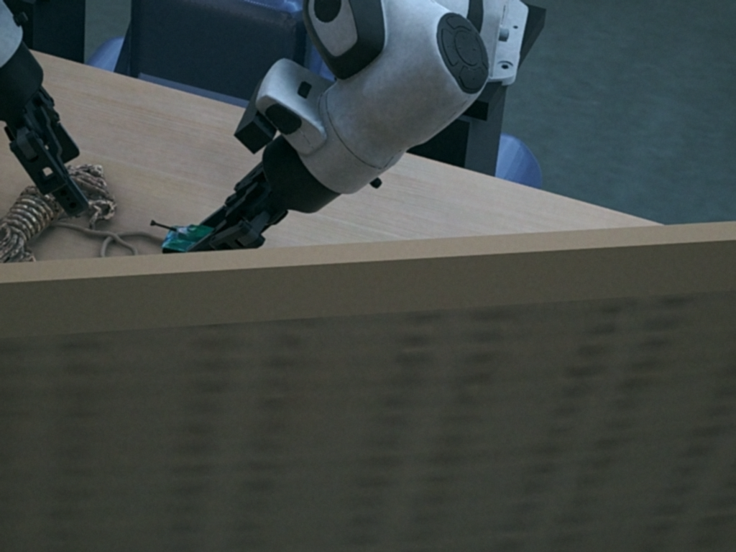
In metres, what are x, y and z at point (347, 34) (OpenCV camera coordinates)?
(-0.018, -0.206, 2.484)

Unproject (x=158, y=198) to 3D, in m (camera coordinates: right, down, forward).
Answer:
(-0.208, -0.077, 2.878)

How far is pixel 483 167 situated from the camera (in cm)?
316.0

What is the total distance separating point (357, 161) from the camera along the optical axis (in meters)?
2.51

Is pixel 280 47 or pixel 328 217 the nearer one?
pixel 328 217

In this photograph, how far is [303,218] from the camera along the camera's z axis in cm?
287.0

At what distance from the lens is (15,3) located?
10.337ft

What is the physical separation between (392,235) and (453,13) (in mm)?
425

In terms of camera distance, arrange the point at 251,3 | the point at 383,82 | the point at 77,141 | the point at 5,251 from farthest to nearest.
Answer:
the point at 251,3 → the point at 77,141 → the point at 5,251 → the point at 383,82

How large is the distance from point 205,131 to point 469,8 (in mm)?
482

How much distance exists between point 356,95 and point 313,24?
7.4cm

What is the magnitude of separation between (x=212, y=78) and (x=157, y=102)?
20.2 cm

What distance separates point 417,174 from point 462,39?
0.48 m

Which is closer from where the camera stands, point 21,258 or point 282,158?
point 282,158

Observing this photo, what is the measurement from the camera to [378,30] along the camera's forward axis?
247.7 centimetres

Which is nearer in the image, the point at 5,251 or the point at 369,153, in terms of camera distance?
the point at 369,153

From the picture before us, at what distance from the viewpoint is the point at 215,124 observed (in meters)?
2.99

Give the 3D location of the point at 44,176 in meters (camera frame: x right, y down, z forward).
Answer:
(-0.291, -0.089, 2.608)

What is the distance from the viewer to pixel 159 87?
303.2cm

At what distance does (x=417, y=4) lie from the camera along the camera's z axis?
97.67 inches

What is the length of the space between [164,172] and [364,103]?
1.549 feet

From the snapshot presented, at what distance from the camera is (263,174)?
260.9cm

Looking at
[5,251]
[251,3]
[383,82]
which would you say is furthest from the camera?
[251,3]
